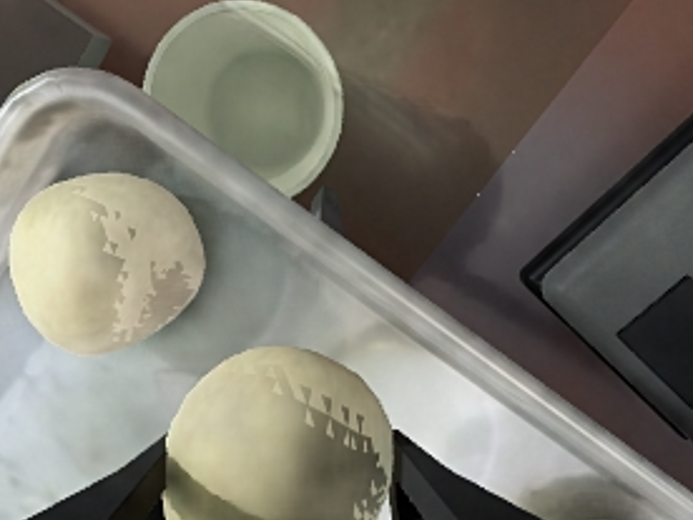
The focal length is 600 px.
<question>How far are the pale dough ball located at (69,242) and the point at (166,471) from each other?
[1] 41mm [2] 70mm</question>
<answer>2</answer>
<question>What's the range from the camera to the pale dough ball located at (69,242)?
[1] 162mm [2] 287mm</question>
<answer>1</answer>
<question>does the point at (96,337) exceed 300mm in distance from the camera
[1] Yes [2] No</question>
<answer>2</answer>
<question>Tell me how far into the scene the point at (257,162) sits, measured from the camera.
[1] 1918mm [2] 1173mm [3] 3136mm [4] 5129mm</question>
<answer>2</answer>
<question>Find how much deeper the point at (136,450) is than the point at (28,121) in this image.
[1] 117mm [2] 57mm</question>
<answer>2</answer>
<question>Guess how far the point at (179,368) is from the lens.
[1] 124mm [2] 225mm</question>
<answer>2</answer>
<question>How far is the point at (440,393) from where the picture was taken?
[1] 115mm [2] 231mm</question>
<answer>2</answer>
